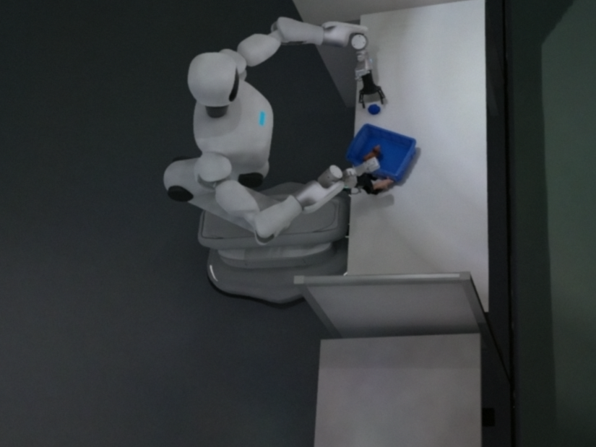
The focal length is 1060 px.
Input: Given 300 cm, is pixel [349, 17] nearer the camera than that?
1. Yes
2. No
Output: 2. No
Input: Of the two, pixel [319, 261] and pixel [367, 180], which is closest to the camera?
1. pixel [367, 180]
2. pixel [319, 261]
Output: 1. pixel [367, 180]
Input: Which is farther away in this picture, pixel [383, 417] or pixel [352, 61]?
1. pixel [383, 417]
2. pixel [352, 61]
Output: 2. pixel [352, 61]
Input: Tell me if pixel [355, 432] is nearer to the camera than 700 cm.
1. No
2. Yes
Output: 2. Yes
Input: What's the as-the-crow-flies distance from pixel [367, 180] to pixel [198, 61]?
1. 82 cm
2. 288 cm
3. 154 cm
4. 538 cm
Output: 1. 82 cm
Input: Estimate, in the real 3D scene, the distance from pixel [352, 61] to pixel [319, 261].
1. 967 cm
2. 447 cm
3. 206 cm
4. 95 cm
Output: 4. 95 cm
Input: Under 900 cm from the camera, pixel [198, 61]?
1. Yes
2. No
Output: 1. Yes
